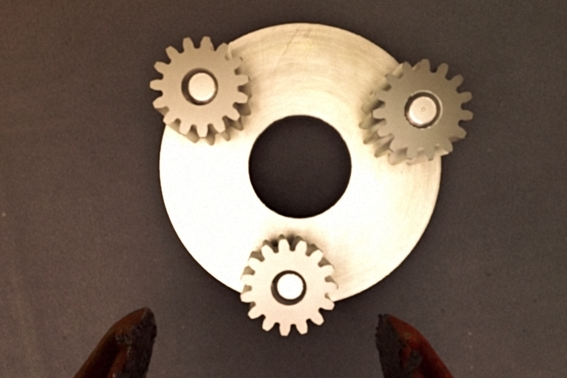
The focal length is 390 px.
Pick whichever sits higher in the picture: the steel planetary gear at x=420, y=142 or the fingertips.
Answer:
the steel planetary gear at x=420, y=142
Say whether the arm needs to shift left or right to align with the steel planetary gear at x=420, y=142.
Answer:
right
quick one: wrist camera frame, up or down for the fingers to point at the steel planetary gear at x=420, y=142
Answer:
up
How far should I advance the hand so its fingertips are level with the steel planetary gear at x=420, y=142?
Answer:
approximately 7.6 centimeters
